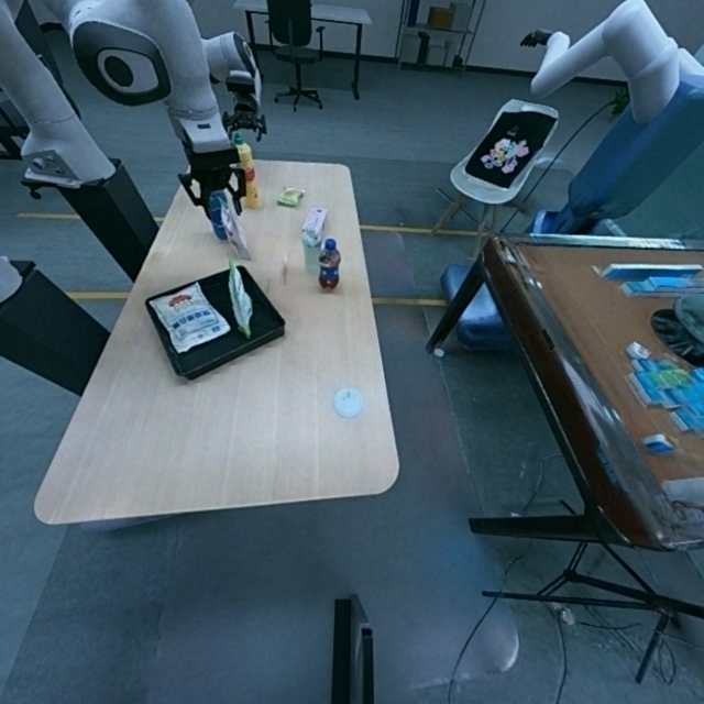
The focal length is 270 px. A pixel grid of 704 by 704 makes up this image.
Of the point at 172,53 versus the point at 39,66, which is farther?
the point at 39,66

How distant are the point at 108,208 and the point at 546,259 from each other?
1.49m

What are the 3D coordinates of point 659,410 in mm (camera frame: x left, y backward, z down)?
(-768, -671, 147)

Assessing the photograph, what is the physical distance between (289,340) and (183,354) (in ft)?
0.86

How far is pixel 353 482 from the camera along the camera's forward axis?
21.80 inches

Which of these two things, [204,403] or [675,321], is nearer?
[204,403]

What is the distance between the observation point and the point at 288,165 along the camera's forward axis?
1224mm

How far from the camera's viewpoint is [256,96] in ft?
3.11

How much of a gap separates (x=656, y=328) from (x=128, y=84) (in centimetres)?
137.5

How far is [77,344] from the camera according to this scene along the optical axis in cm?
72.0

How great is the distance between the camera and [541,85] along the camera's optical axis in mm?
953

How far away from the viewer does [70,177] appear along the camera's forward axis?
0.79 m

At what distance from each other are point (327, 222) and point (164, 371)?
2.442 feet

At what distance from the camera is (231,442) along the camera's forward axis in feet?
1.89

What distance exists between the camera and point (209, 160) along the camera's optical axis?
49.8 cm

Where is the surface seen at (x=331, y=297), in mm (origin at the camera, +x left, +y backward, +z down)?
(62, -819, -166)

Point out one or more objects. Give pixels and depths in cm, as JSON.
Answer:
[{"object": "white round disc", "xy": [341, 402], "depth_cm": 64.2}, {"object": "dark drink bottle", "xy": [330, 282], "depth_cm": 79.7}]

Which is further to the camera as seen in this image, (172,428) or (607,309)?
(607,309)
